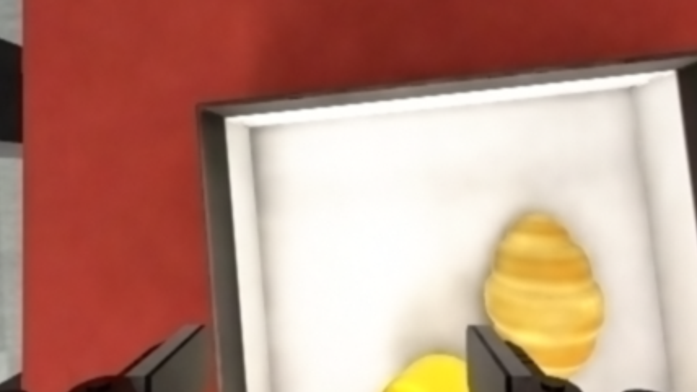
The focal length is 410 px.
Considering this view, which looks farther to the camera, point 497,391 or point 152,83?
point 152,83

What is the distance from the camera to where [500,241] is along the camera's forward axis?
258mm

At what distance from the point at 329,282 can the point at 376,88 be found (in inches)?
5.14

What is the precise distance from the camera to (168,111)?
26.8cm

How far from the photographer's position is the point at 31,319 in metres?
0.280

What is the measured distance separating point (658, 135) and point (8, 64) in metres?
0.739

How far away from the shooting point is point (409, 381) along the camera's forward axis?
223mm

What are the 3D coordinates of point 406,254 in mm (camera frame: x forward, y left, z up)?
(262, -37, -35)

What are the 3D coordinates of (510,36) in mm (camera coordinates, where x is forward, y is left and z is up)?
(254, -106, 105)

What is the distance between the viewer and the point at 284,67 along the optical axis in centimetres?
26.3

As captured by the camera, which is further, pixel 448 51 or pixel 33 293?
pixel 33 293

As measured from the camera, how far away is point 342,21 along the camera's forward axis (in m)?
0.259

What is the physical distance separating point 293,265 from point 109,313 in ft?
0.398

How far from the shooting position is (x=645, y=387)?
25.7 cm

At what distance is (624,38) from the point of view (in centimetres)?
25.0

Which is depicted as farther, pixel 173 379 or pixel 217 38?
pixel 217 38

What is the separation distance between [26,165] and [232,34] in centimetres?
15.7

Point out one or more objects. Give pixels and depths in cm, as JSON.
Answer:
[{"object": "golden croissant", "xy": [549, 306], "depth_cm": 21.7}]
